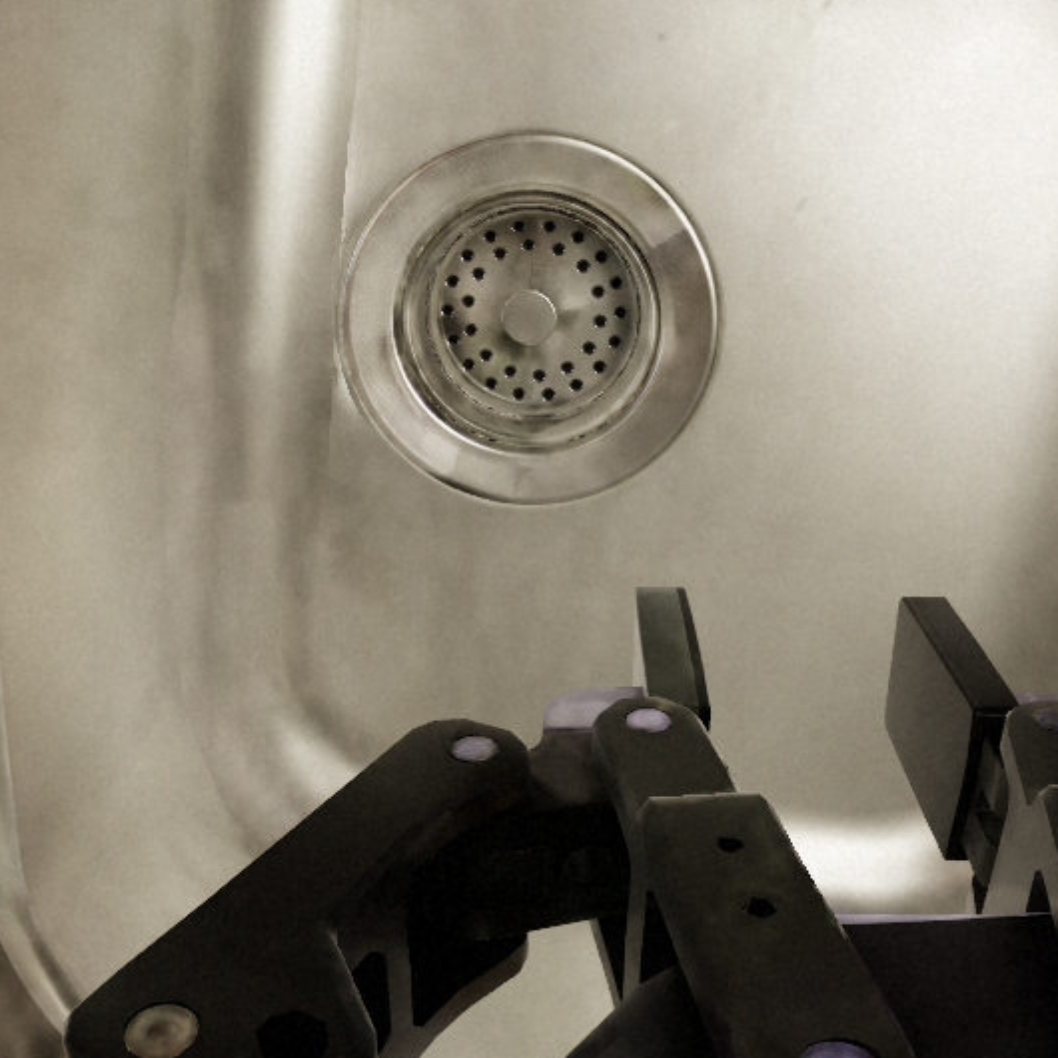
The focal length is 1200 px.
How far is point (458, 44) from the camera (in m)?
0.331
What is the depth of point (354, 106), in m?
0.340
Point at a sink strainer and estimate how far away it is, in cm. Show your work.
Position in the image: (526, 360)
Opposite edges: (403, 319), (658, 319)
Apparent size = 658 - 403 = 255 px
Physical size ≈ 8.0 cm
Distance = focal length * physical size / apparent size = 1200 * 8.0 / 255 = 37.6 cm
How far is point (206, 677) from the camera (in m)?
0.398
